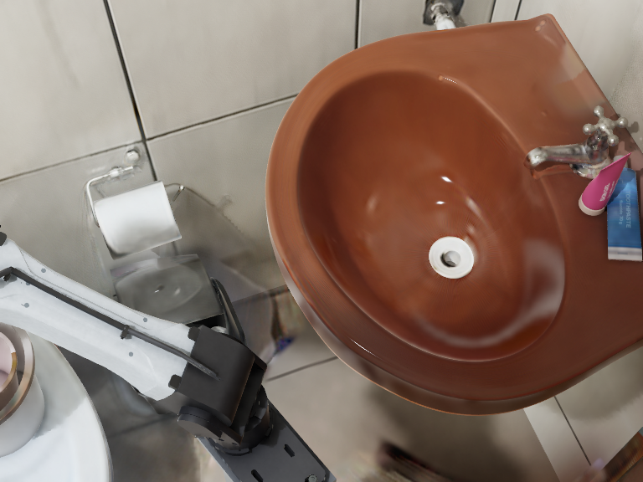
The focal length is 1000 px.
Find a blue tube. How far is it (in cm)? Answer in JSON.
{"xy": [627, 228], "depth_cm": 111.4}
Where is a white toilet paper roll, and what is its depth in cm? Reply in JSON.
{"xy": [143, 214], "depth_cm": 142.5}
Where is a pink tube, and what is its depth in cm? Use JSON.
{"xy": [604, 188], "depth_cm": 108.5}
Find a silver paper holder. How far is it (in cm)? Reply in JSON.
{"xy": [114, 174], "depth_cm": 143.4}
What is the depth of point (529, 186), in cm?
119.1
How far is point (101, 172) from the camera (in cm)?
144.4
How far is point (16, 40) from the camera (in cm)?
116.3
